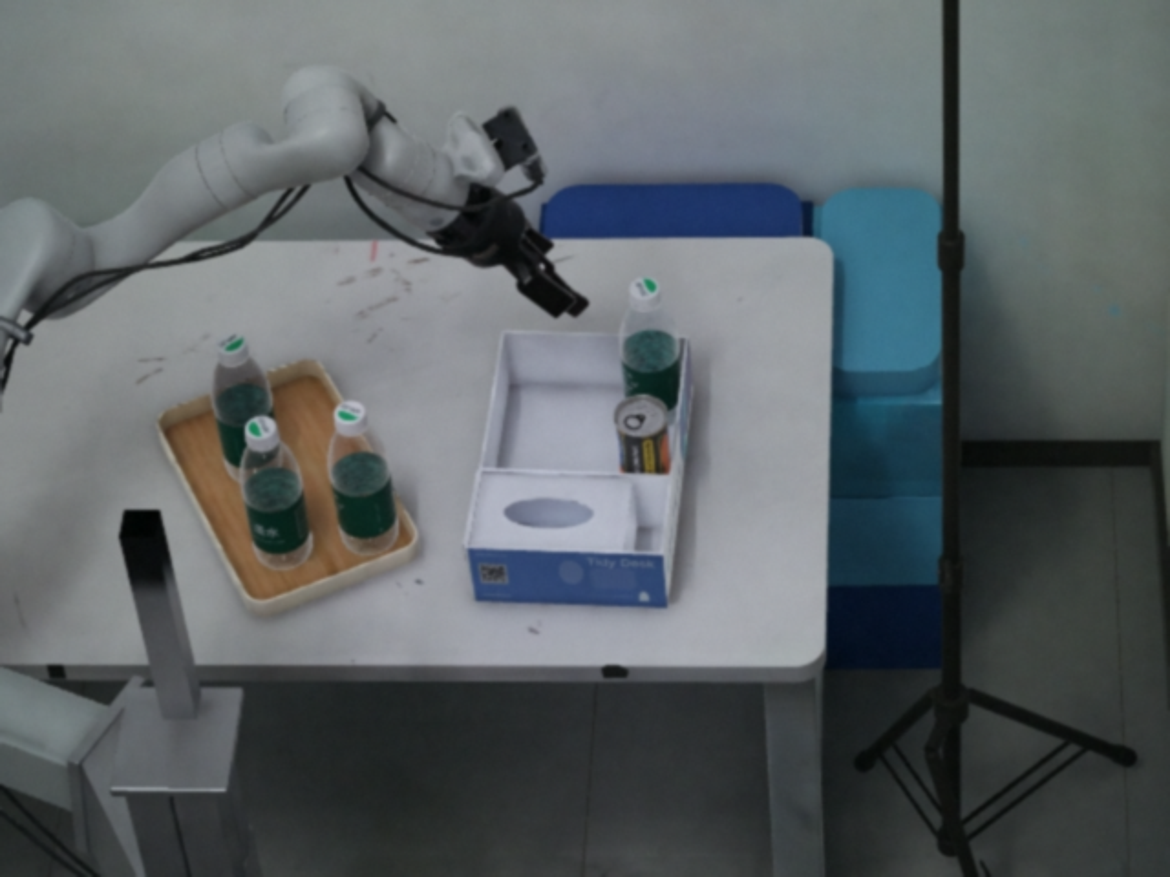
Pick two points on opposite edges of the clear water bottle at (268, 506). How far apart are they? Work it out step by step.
True size ≈ 6.0 cm
Opposite edges: (245, 511), (304, 500)
Size in pixels = √((304 − 245)² + (511 − 500)²) = 60 px
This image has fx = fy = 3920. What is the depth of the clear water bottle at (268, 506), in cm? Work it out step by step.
Depth = focal length × true size / size in pixels = 3920 × 6.0 / 60 = 392.0 cm
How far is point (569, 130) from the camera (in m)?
4.341
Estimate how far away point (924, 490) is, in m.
4.277
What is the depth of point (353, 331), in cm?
419.2
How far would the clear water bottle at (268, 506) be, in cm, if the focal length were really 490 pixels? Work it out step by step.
Depth = focal length × true size / size in pixels = 490 × 6.0 / 60 = 49.0 cm
